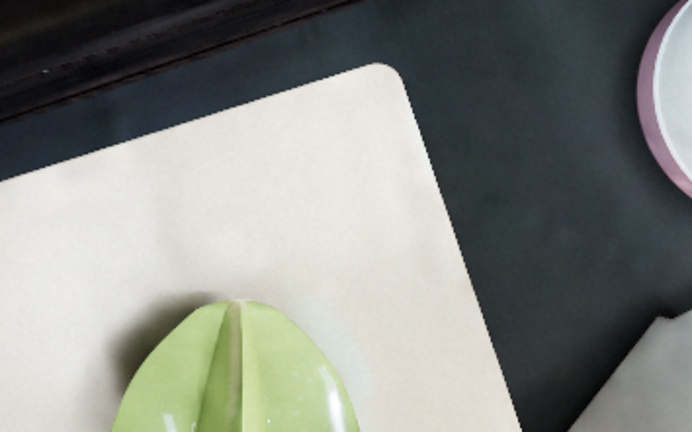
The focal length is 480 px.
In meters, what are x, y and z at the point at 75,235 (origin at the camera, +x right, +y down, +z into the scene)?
(-0.072, 0.005, 0.115)

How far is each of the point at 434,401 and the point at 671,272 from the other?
19.1 cm

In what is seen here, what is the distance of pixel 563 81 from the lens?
26.0cm

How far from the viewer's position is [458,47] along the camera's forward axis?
249mm

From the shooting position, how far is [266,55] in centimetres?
22.9

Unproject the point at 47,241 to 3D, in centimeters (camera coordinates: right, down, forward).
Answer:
(-7.9, 0.7, 11.4)

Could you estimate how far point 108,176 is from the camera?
0.382ft

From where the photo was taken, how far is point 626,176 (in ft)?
0.879

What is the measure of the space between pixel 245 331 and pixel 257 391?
0.011m

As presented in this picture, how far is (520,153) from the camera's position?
0.257 metres

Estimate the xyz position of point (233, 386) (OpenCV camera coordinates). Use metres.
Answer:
(-0.021, 0.030, 0.088)

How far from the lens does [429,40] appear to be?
0.245 m

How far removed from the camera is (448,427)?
0.138 m

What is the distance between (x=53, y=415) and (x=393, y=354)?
0.090 meters

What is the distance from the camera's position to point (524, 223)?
0.259 m
